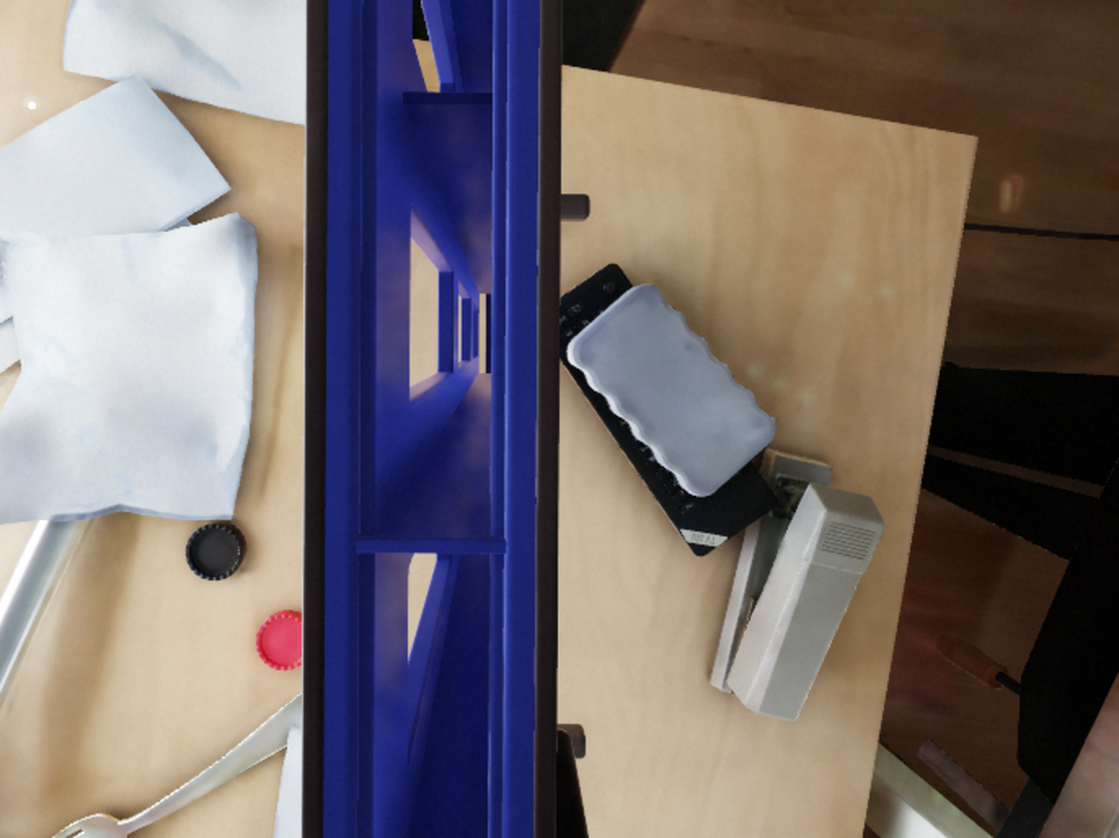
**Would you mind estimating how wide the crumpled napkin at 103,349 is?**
~128 mm.

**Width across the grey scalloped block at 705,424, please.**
~55 mm.

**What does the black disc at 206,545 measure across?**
~33 mm.

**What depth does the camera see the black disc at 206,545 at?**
~316 mm.

